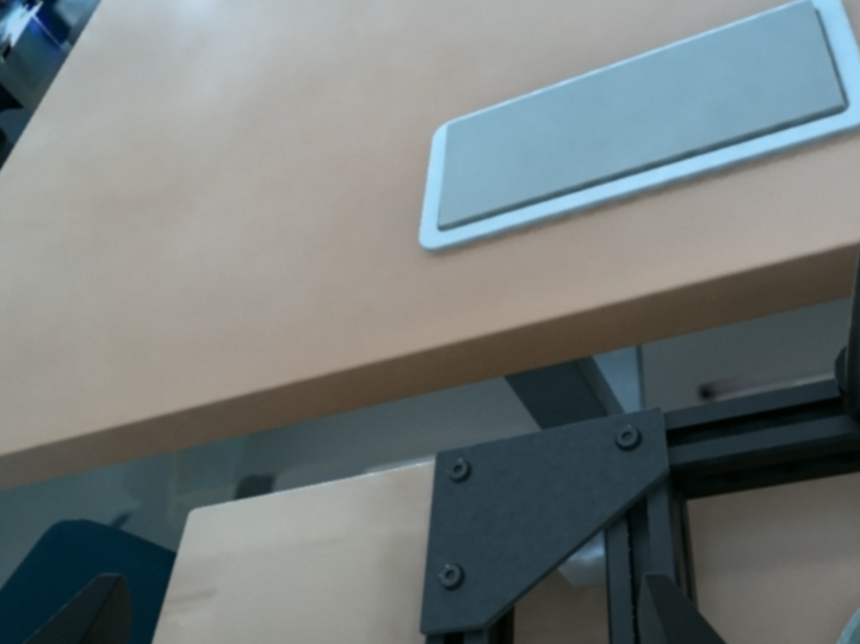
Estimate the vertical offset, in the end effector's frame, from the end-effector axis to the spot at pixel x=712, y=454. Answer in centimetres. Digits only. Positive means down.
4.6
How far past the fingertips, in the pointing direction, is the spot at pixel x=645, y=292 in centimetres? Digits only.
18.4
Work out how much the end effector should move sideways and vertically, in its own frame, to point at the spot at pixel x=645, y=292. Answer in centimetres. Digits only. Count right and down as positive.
(7.9, 3.7)
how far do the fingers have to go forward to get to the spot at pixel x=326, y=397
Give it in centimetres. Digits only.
21.9
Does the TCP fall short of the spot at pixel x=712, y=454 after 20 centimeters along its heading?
No.
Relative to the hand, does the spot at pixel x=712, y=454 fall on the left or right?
right
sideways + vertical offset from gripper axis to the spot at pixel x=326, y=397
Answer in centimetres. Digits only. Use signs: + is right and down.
(-4.2, 10.3)
